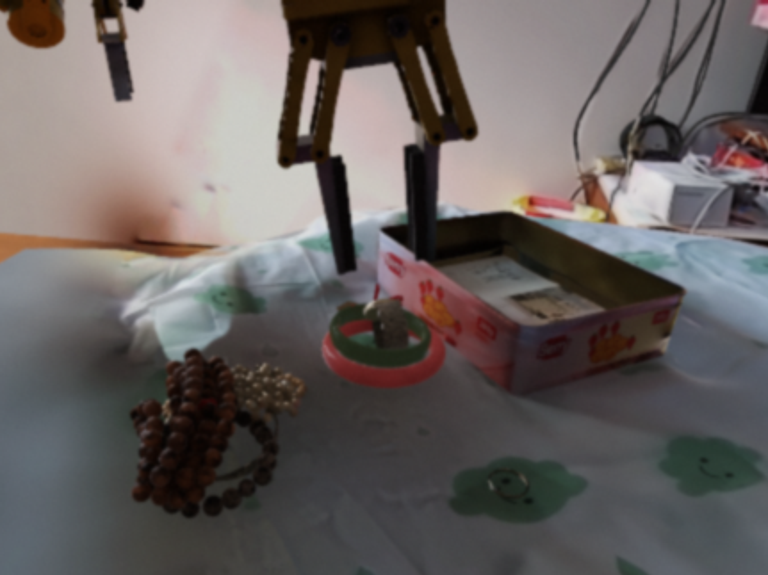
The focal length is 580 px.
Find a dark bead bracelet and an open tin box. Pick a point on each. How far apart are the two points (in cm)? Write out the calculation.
Dark bead bracelet: pixel (268, 463), depth ≈ 28.6 cm
Open tin box: pixel (608, 348), depth ≈ 38.9 cm
Gap across the image ≈ 22.5 cm
Depth gap = 38.9 − 28.6 = 10.3 cm
Straight-line distance = √(gap across the image² + depth gap²) = √(22.5² + 10.3²) = 24.7 cm
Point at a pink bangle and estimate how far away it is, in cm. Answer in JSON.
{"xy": [385, 381], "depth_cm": 36.4}
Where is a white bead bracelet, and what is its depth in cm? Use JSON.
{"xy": [262, 387], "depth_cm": 32.3}
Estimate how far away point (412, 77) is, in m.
0.296
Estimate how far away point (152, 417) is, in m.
0.285
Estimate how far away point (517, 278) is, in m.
0.524
